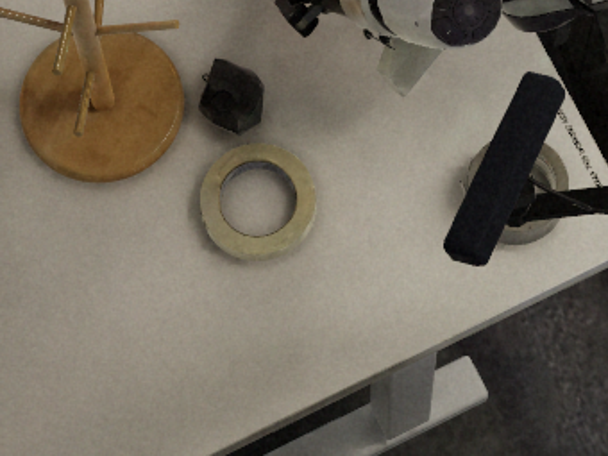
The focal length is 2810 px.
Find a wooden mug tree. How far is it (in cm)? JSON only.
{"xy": [113, 86], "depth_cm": 285.1}
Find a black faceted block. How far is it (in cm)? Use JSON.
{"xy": [231, 92], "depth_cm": 281.6}
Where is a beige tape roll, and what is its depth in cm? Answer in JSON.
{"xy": [261, 247], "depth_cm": 279.2}
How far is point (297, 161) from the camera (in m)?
2.826
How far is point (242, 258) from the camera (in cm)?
280.8
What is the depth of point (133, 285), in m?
2.796
